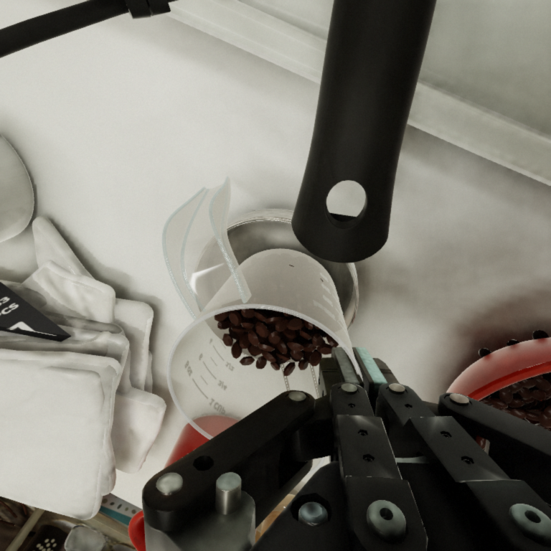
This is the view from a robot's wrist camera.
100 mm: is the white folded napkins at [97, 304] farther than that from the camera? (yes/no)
Yes.
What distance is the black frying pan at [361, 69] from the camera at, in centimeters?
Close to 8.5 cm.
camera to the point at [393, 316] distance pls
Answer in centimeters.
Approximately 21.8 cm.
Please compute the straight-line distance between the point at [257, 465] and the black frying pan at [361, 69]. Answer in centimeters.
I'd say 10.5 cm.
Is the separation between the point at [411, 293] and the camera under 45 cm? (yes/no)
Yes.
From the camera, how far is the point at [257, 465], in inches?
Estimated at 3.6 in.
